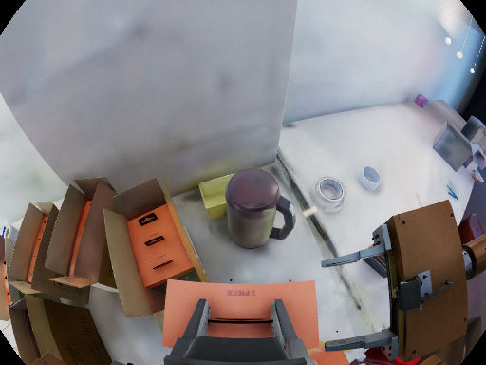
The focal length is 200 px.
how far the jug at (261, 228) from gripper fingers
[centimetres]
Answer:
33.0 centimeters
In this wrist-cam shot, is the brown carton at (154, 299) on the left or the right side of the fingers?
Answer:
Left
How far must the end effector move forward until its tips are level with the brown carton at (154, 299), in centimetres?
Answer:
18.9 centimeters
Where does the packed box at (158, 245) sit, left or right, with respect to the gripper?
Answer:
Left
How deep is the packed box at (158, 245) relative to the fingertips, in the gripper's pointing direction, in centimetres?
Answer:
24.4 centimeters
